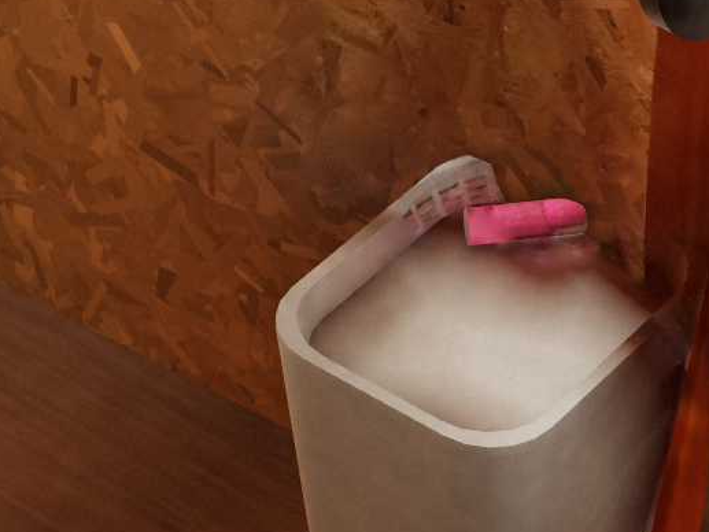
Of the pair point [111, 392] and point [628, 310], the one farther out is point [111, 392].
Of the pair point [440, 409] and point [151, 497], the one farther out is point [151, 497].
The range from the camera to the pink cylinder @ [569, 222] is 2.88 meters.
